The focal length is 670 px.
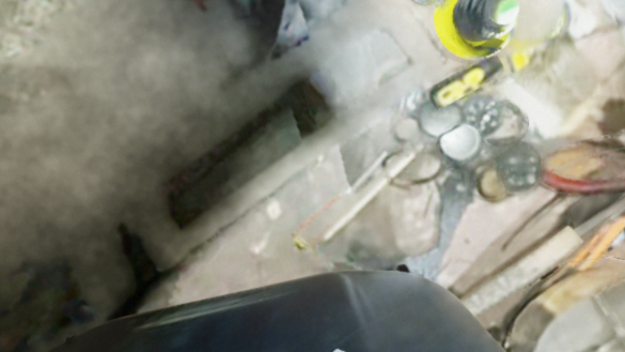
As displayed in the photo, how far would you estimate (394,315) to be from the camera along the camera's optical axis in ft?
1.631

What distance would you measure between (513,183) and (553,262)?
0.318 feet

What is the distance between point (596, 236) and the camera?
29.24 inches

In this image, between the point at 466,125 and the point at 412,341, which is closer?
the point at 412,341

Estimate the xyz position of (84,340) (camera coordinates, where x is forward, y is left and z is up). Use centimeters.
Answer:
(58.0, 19.7, -14.2)

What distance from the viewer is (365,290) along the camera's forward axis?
559 mm

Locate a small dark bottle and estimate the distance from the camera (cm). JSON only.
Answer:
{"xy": [495, 11], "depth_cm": 62.1}

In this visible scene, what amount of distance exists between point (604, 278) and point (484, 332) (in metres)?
0.257

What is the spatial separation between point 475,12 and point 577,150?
7.81 inches

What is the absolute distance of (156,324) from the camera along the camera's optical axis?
1.883 feet

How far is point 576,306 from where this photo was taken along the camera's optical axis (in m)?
0.699

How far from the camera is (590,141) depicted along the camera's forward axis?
0.722m

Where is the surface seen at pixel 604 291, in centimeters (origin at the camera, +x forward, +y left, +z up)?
(67.2, -29.5, -11.7)

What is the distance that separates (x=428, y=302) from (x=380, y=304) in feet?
0.141

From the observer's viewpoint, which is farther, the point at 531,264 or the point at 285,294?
the point at 531,264

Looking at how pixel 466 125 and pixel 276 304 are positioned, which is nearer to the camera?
pixel 276 304

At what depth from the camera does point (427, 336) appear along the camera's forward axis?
17.86 inches

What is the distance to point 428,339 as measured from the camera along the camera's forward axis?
44.7cm
